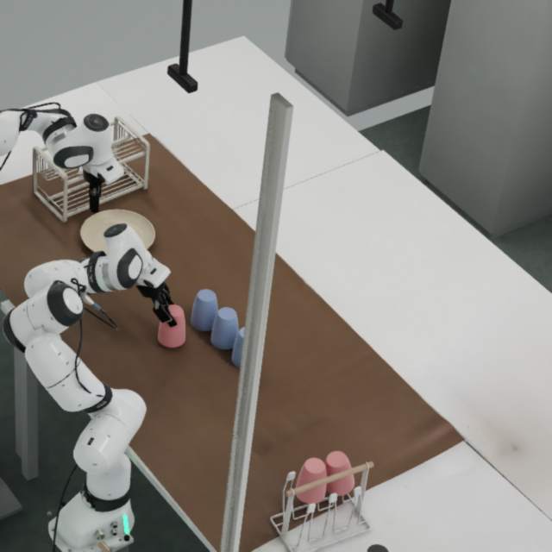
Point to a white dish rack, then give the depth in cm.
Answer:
(39,151), 484.0 cm

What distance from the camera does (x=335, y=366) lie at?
452.6cm

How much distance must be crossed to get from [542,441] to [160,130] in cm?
171.3

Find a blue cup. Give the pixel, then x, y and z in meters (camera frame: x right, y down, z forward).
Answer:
(230,330), at (-0.127, 0.154, 4.495)

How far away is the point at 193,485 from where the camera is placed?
4.146 meters

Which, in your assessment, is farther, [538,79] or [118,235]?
[538,79]

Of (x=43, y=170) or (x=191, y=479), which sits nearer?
(x=191, y=479)

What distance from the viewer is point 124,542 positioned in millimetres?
4101

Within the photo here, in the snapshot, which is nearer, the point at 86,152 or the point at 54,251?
the point at 86,152

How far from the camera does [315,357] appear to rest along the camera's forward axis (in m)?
4.548

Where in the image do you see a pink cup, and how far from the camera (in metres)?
[164, 335], 4.486 metres

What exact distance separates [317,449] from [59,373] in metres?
0.811

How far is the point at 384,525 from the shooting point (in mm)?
4107

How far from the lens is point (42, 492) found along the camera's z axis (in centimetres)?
505.0

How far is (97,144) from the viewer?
4.407 meters

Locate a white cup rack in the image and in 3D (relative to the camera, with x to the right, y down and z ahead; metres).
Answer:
(358, 492), at (0.206, 0.540, 3.991)

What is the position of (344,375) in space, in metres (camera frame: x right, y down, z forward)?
(0.193, 0.281, 4.504)

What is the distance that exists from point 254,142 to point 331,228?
1.614 ft

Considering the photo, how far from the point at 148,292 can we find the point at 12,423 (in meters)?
1.117

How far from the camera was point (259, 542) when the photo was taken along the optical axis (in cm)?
402.3

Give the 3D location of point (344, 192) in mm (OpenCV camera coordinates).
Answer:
(220, -267, 5120)
